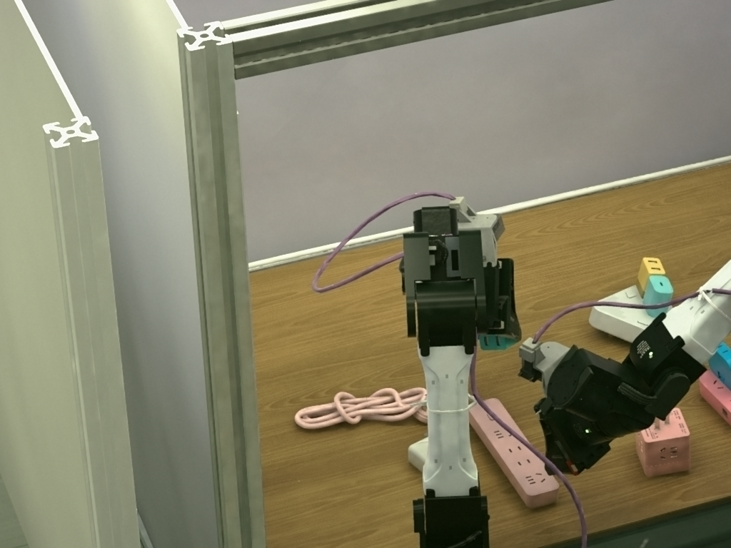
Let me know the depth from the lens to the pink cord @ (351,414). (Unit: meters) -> 3.41
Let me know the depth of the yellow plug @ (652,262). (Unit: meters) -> 3.57
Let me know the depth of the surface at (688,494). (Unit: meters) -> 3.28
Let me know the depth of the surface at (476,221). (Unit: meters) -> 3.35
